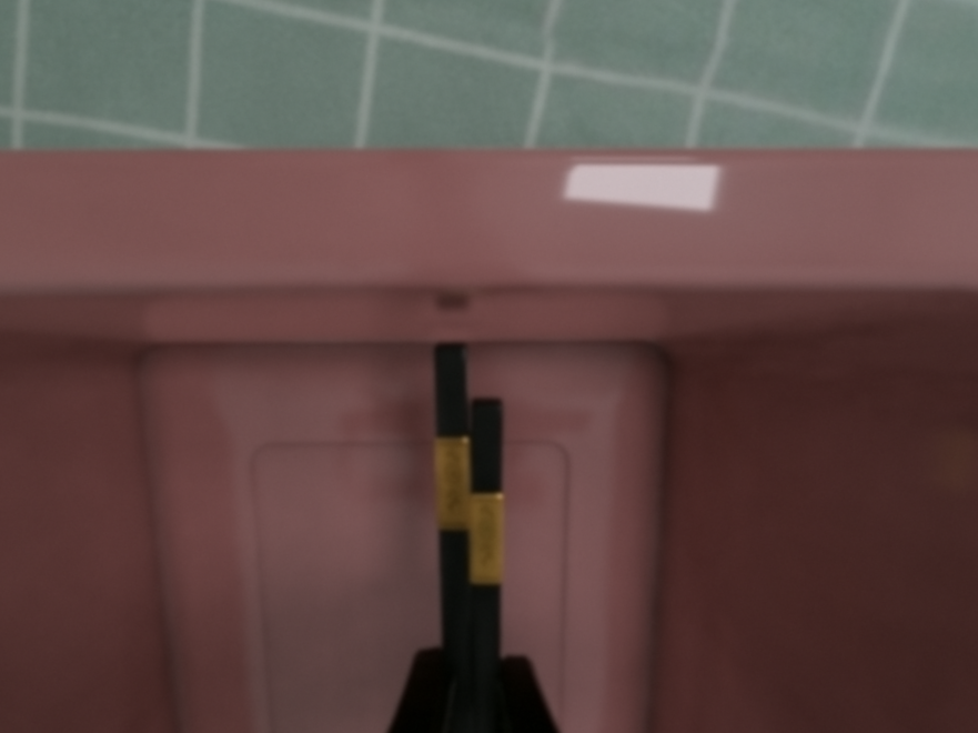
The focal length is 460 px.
**Question:** How far up or down in the gripper frame must the TCP shift to be aligned with point x=783, y=369 (centimeters)?
**Answer:** In the wrist camera image, the vertical offset of point x=783, y=369 from the gripper's pointing line is 7.2 centimetres up.

**Question:** Is point x=658, y=678 right of the gripper or left of it?
**Answer:** The side of the gripper that point x=658, y=678 is on is the right.

**Question:** need to line the fingers up with point x=783, y=369, which way, left or right?
**Answer:** The lateral correction needed for point x=783, y=369 is to the right.

**Question:** How much approach distance remains between the fingertips and point x=658, y=678 (centimeters)?
**Answer:** Along where the gripper points, the separation between its tips and point x=658, y=678 is 4.5 centimetres.

